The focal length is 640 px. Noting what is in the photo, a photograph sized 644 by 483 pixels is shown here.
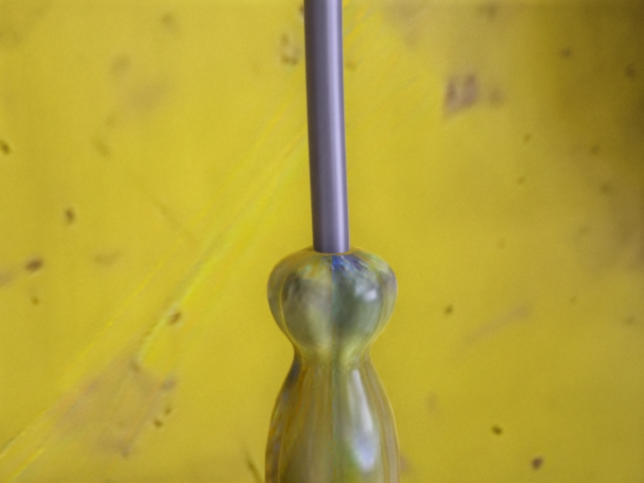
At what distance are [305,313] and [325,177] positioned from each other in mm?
18

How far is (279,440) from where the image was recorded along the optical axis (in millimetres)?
88

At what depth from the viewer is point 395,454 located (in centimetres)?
9.0

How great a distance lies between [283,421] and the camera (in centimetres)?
8.8

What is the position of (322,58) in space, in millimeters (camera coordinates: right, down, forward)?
(0, -23, 81)

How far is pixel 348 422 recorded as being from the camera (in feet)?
0.275

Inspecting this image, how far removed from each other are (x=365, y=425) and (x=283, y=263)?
24 millimetres

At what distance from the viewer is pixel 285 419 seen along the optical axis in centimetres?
8.7

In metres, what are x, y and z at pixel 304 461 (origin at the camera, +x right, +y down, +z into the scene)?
(-0.002, 0.029, 0.084)

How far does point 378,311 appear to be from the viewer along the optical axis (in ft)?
0.267

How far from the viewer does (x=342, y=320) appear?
3.14 inches

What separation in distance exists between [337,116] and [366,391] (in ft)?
0.120

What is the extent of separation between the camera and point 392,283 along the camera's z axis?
8.4 centimetres
